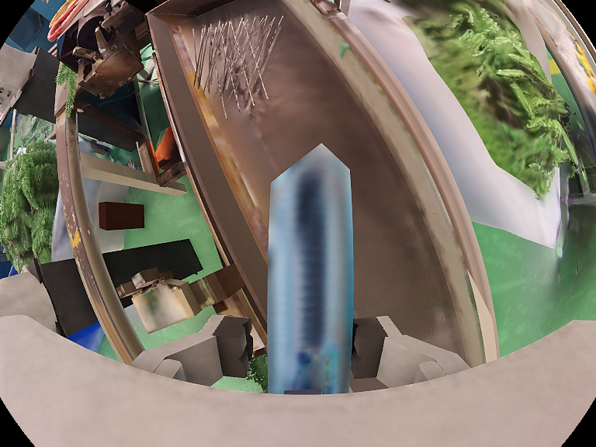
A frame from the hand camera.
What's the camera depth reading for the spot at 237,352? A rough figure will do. 0.07 m
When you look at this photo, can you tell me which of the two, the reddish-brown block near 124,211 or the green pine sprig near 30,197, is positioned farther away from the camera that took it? the reddish-brown block
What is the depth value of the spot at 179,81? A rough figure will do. 0.18 m
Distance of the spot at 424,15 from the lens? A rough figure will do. 0.35 m
